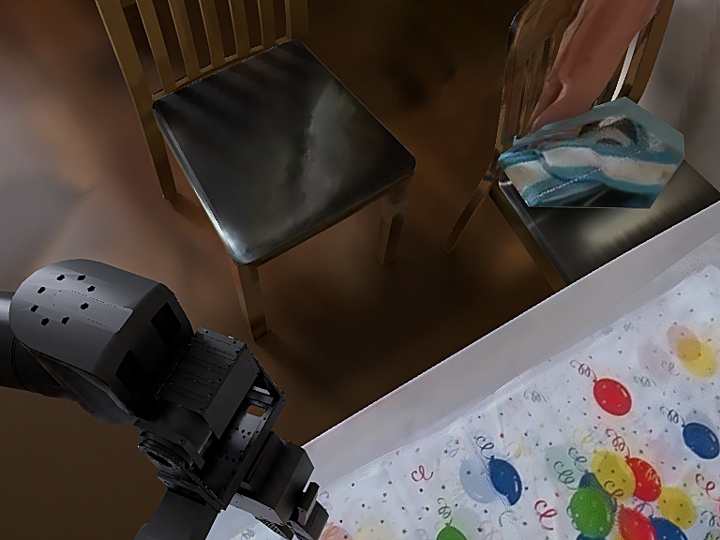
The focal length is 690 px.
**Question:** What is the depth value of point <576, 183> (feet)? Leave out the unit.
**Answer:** 4.1

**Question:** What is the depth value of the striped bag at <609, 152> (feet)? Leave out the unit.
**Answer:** 4.1

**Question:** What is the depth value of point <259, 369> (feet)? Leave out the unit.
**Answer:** 1.7

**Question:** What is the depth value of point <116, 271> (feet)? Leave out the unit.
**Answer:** 1.6

